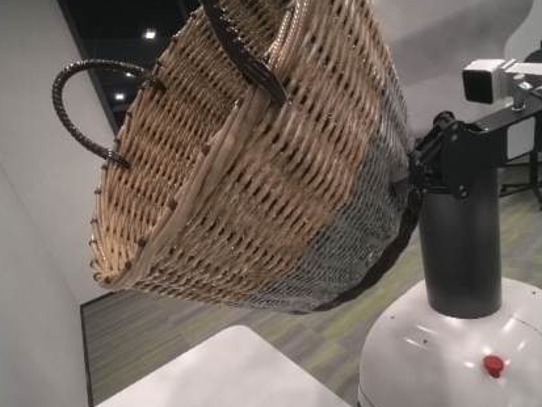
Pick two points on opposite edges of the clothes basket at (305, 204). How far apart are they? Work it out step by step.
True size ≈ 39.3 cm
Edges: (91, 153), (399, 82)
Size in the image = √((399 − 91)² + (153 − 82)²) = 316 px
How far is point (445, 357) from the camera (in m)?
0.64
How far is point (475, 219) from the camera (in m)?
0.62
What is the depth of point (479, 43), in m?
0.49
